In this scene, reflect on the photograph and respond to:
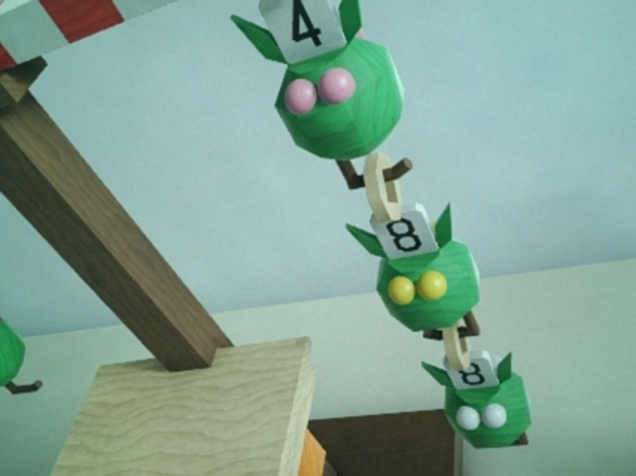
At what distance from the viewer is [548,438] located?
40.4cm

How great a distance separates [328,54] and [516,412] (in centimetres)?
18.8

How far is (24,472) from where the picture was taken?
0.57 metres

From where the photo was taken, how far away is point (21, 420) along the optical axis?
0.62 m

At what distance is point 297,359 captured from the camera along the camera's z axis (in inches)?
11.94

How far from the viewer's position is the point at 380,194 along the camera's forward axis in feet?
0.76

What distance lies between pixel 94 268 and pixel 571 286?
0.33 metres

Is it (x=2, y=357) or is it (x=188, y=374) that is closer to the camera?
(x=188, y=374)

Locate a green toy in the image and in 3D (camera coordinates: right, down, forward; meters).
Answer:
(486, 387), at (0.076, 0.067, 0.313)

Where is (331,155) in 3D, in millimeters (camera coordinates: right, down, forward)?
(4, -25, 213)

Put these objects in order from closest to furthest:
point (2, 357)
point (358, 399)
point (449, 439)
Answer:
1. point (2, 357)
2. point (449, 439)
3. point (358, 399)

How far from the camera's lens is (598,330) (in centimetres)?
44.1

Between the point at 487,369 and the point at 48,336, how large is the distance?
527mm

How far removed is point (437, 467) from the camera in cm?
39.9

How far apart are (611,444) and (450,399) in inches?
5.01

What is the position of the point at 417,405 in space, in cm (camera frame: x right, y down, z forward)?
(6.6, 11.0, 45.7)

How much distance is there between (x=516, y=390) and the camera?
313 millimetres

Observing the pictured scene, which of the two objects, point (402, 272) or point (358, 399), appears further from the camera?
point (358, 399)
